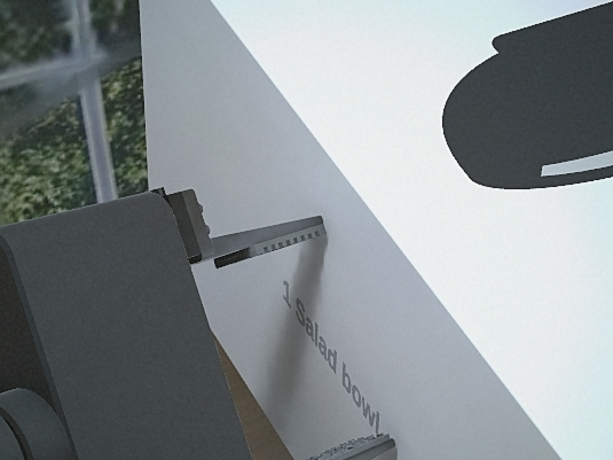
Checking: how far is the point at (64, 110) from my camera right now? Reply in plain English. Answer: The camera sees the point at (64, 110) at a depth of 1265 millimeters.
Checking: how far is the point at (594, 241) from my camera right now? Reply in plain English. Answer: The camera sees the point at (594, 241) at a depth of 698 millimeters.
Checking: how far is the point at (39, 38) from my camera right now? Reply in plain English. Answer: The camera sees the point at (39, 38) at a depth of 1229 millimeters.
